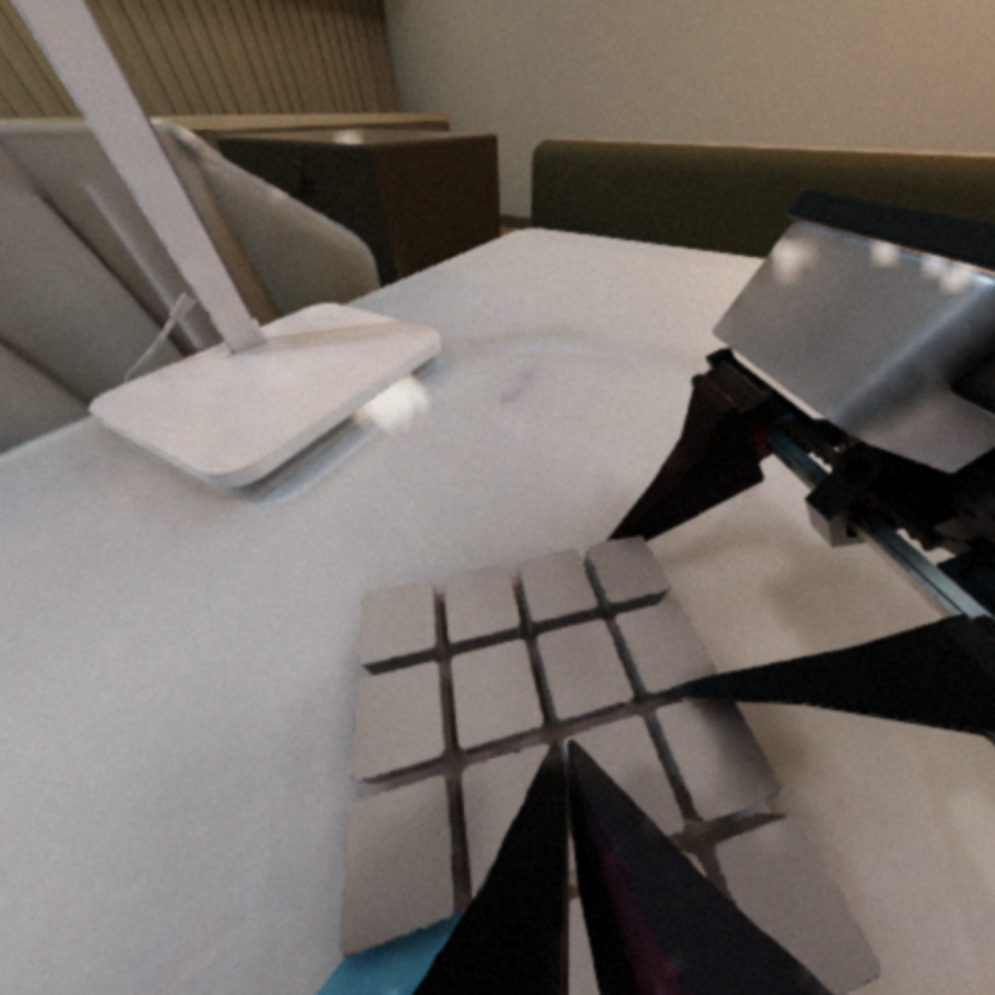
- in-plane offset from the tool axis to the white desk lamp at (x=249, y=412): left by 8 inches, then up by 4 inches
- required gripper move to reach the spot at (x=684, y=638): right by 2 inches, then up by 0 inches, then forward by 2 inches
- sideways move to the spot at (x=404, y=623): left by 2 inches
